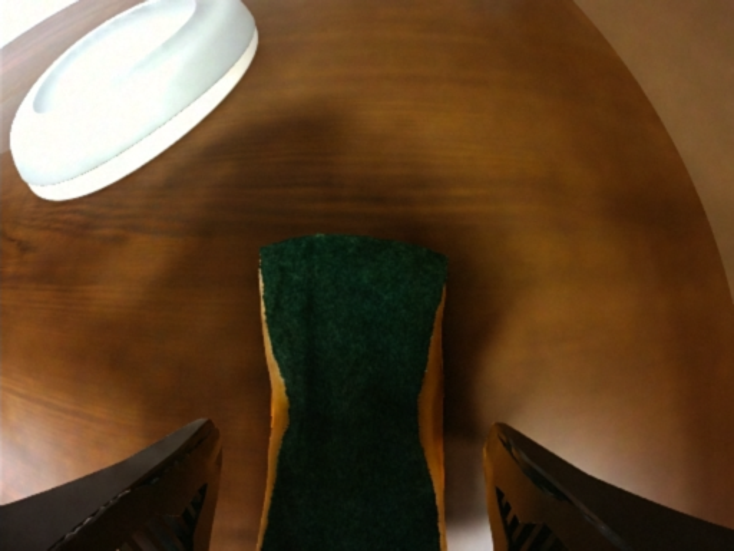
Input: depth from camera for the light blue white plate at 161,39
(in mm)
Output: 134 mm.
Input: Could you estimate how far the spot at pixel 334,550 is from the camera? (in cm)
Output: Close to 6.4 cm.
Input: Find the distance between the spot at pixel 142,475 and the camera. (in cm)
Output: That's 4.9 cm.
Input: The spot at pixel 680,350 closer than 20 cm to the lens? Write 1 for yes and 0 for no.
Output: 1
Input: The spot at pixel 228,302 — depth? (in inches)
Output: I'd estimate 4.6 in.
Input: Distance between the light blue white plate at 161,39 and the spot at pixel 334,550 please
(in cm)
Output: I get 22.7 cm.
